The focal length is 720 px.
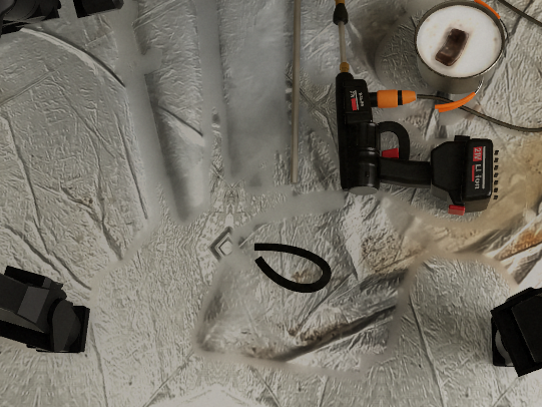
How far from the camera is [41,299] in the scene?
901 millimetres

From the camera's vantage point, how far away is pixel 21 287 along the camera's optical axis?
2.868ft

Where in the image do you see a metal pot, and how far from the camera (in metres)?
(472,19), 1.016 metres

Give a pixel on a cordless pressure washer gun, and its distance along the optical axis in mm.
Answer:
(465, 160), 948 mm

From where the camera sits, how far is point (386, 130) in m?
1.022

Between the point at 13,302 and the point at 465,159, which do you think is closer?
the point at 13,302

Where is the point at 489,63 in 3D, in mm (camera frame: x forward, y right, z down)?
(992, 307, -196)

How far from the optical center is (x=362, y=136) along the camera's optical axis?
100.4 centimetres

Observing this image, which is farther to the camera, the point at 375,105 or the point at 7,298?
the point at 375,105

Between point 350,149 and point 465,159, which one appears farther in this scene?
point 350,149

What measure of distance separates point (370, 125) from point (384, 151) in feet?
0.137

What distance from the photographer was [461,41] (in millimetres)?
1005

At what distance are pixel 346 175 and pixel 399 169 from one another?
74 millimetres

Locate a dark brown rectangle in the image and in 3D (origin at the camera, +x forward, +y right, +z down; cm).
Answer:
[452, 48], at (100.3, 25.7, -21.9)

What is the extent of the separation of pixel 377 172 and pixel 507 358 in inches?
11.72

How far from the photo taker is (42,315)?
0.906 m

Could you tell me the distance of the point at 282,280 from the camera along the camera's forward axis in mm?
1012

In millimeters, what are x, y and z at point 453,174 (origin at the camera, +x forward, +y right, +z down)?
(957, 246, -38)

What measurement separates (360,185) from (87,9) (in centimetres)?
41.5

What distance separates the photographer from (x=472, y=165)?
3.094 ft
